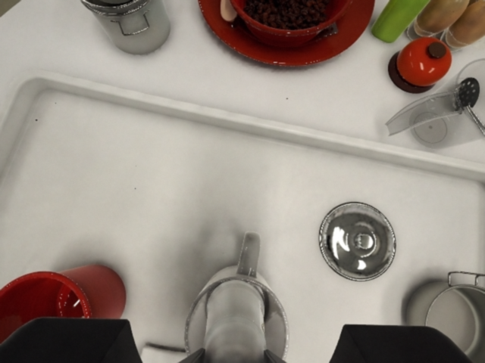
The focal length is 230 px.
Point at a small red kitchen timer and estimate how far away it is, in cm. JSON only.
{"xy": [423, 72], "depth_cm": 29.9}
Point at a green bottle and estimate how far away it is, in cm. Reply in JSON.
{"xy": [410, 9], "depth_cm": 29.0}
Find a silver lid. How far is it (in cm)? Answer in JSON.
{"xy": [358, 258], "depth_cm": 27.1}
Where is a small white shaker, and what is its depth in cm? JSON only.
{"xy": [225, 318], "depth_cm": 13.7}
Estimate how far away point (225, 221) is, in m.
0.287
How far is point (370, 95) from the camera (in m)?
0.328
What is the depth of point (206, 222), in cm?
28.6
